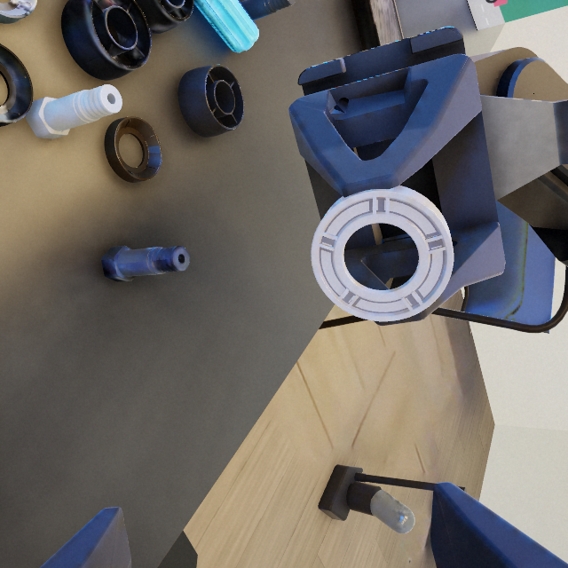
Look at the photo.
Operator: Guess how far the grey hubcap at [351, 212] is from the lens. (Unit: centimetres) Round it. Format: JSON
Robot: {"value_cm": 16}
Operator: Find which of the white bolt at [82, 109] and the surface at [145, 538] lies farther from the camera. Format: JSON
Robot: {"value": "surface at [145, 538]"}
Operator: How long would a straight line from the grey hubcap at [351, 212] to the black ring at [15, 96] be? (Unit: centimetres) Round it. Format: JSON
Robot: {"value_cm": 21}
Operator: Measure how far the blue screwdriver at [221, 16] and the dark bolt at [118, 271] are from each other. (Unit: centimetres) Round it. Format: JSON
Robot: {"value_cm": 20}
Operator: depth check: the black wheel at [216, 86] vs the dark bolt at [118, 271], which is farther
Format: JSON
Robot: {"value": "black wheel"}
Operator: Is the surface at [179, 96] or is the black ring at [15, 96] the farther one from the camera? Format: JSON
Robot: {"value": "surface at [179, 96]"}
